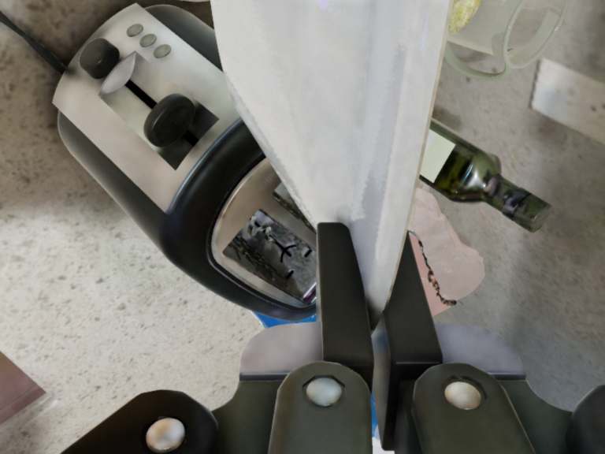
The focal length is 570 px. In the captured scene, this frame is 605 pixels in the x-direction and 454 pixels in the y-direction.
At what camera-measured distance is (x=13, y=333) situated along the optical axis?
55.7 centimetres

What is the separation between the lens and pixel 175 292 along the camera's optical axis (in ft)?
2.208

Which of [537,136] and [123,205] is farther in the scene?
[537,136]

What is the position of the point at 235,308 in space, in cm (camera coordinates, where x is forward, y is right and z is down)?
(76.9, -8.9, 10.9)

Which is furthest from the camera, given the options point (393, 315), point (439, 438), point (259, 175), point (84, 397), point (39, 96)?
point (84, 397)

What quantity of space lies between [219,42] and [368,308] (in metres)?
0.060

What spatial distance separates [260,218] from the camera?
553mm

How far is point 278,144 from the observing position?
0.111 meters

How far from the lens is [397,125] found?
62mm

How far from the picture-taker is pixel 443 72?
29.30 inches

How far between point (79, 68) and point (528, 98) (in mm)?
485

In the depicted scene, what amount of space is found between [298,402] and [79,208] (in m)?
0.501

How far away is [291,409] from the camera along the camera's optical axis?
69 millimetres

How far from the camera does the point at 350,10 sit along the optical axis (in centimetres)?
7.3

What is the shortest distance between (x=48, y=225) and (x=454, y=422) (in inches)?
20.15

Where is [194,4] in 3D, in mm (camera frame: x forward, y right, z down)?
(486, -91, -189)

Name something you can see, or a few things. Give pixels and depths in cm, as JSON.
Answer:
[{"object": "green bottle", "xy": [450, 164], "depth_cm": 54.3}, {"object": "black power cord", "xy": [38, 48], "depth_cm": 42.0}]

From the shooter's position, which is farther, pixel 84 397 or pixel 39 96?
pixel 84 397
